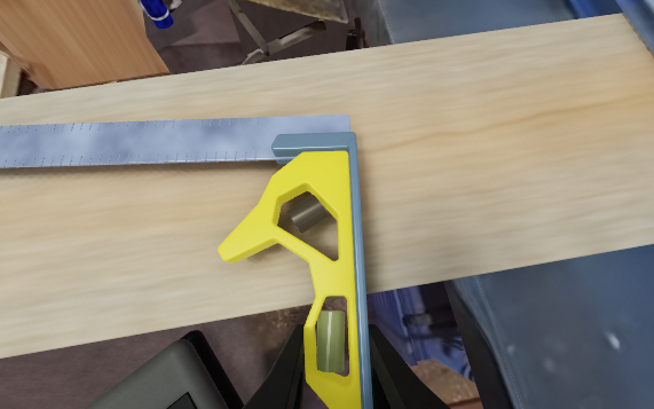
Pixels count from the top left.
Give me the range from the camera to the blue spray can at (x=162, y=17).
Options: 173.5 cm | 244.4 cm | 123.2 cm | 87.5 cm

87.5 cm

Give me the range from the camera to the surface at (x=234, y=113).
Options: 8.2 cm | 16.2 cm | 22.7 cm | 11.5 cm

16.2 cm

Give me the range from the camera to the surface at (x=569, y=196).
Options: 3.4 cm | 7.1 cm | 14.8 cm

14.8 cm

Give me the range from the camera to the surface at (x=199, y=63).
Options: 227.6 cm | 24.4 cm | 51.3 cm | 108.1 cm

108.1 cm

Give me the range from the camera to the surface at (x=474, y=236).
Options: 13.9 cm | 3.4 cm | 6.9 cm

13.9 cm

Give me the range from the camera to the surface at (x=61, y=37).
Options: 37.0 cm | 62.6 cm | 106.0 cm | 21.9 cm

106.0 cm

